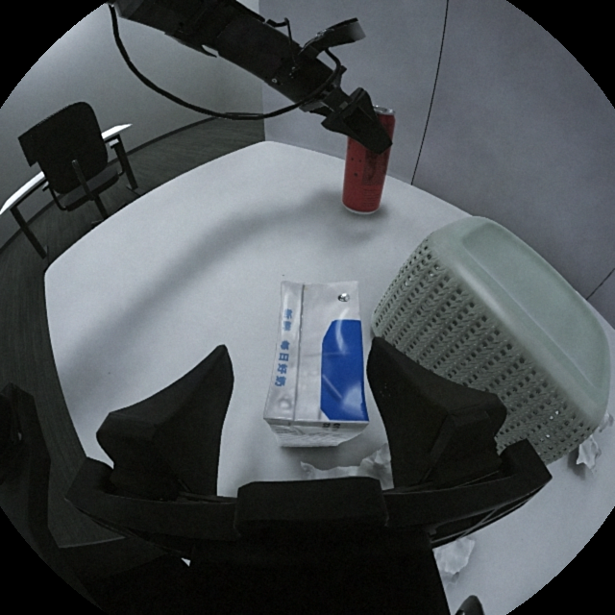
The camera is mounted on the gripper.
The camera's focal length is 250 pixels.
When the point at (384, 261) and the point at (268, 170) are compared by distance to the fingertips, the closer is the point at (384, 261).
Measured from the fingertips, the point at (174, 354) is 14.6 cm away.
